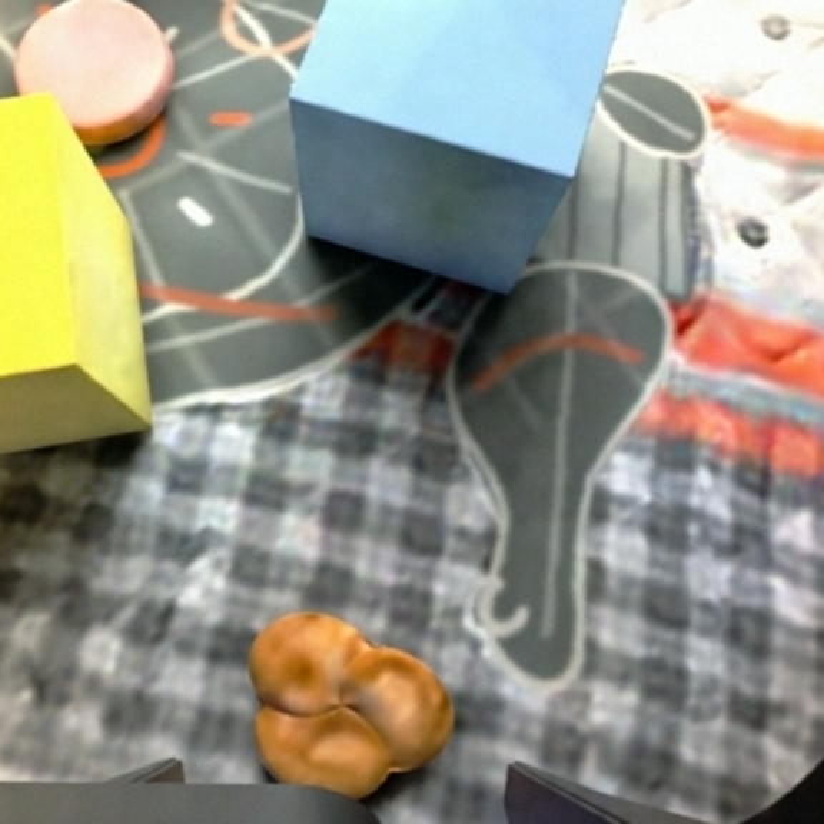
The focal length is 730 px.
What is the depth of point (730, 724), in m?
0.173
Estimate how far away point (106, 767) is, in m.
0.174
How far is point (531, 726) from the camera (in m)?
0.174
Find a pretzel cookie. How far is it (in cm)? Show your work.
Pixel: (338, 705)
Edges: (253, 688), (451, 730)
Size in pixels = √((451 − 253)² + (730 − 688)²) = 202 px
True size ≈ 4.6 cm
Depth = focal length × true size ÷ size in pixels = 730 × 4.6 ÷ 202 = 16.6 cm
